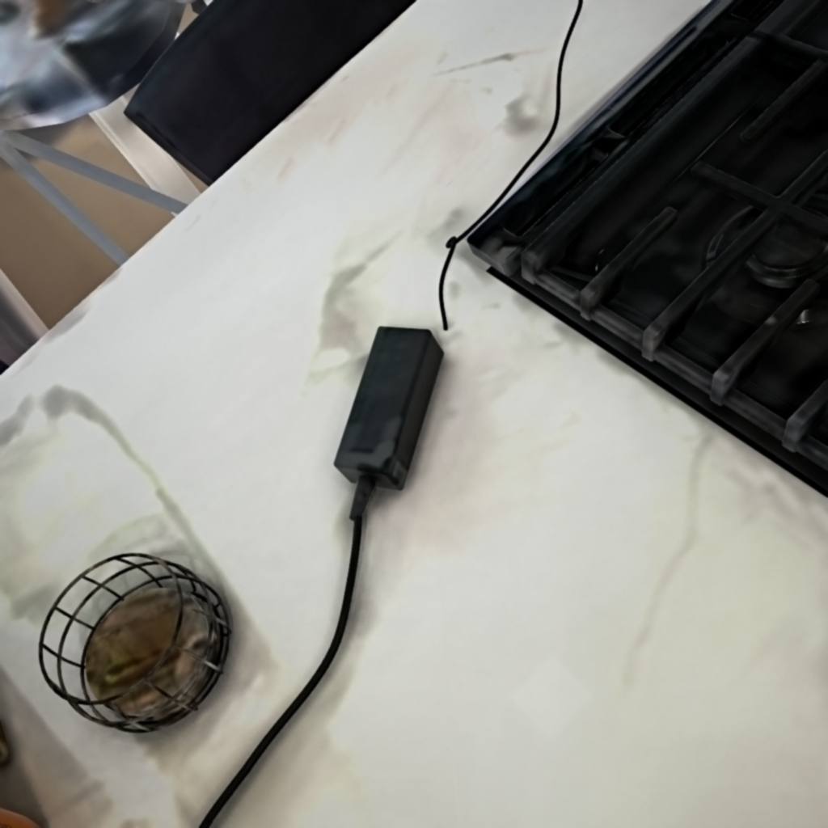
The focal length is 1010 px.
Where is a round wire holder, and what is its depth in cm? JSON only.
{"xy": [165, 563], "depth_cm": 69.6}
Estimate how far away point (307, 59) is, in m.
1.18
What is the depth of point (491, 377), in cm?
74.9
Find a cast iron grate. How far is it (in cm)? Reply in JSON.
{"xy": [547, 258], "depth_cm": 75.7}
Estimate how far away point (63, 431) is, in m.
0.90
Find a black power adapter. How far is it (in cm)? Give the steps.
Pixel: (384, 424)
Edge pixels: (356, 515), (413, 328)
Size in pixels = sqrt((413 - 356)^2 + (515 - 328)^2) = 195 px
Physical size ≈ 14.8 cm
Distance = focal length * physical size / size in pixels = 1010 * 14.8 / 195 = 76.7 cm
